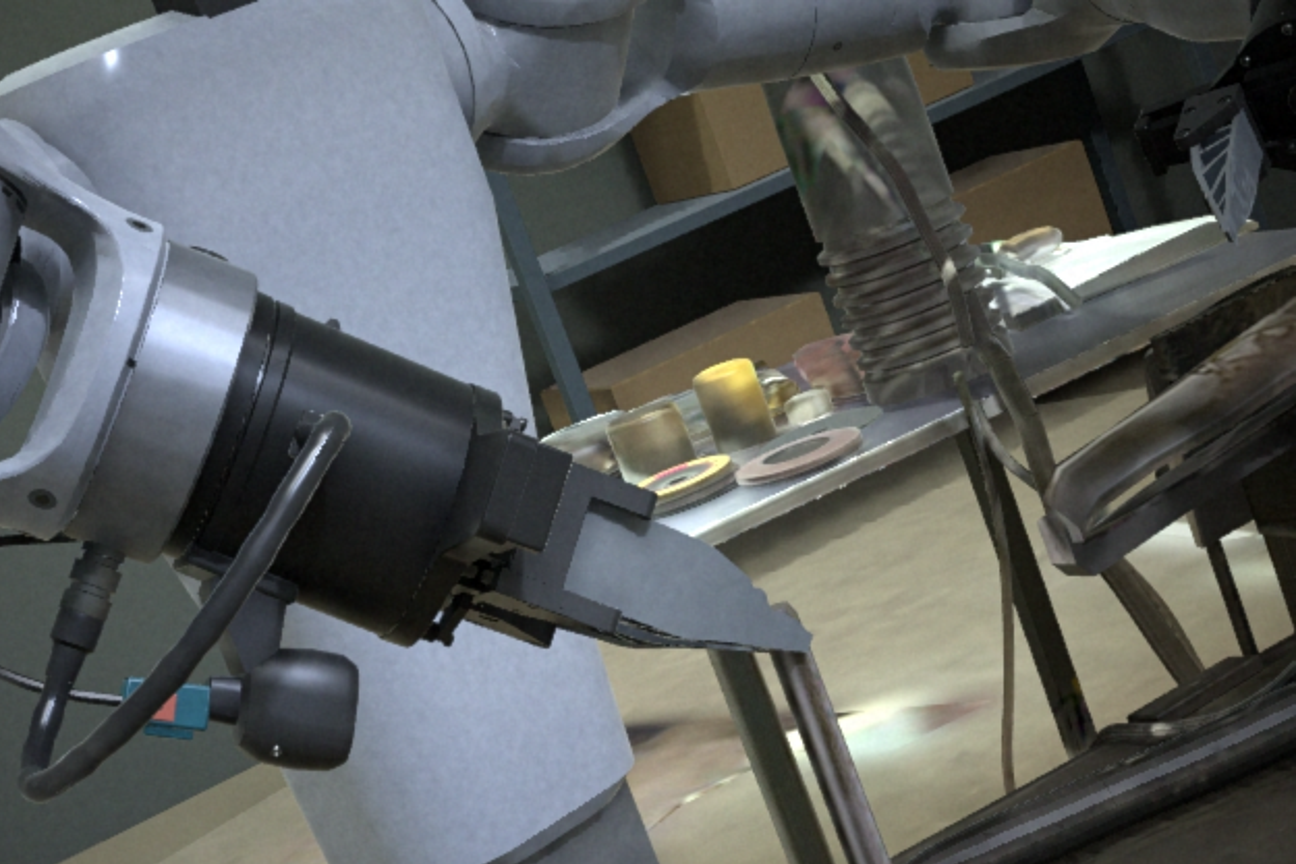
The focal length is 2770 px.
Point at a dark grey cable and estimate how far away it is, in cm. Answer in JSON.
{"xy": [1195, 763], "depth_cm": 113.5}
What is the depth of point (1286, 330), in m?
1.243
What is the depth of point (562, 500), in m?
0.667
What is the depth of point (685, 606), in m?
0.682
